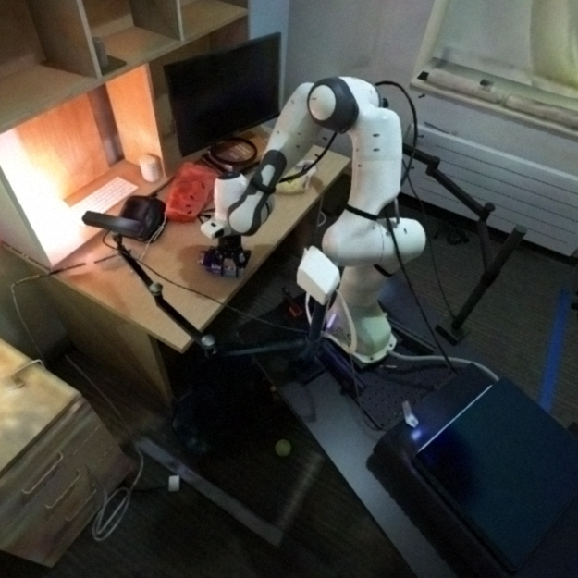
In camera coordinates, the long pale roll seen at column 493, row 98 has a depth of 7.7 feet.
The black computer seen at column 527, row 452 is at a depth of 3.2 feet.
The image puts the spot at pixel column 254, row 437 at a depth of 5.8 feet.
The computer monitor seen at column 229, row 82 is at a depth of 5.2 feet.
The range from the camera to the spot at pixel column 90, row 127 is 5.2 feet.
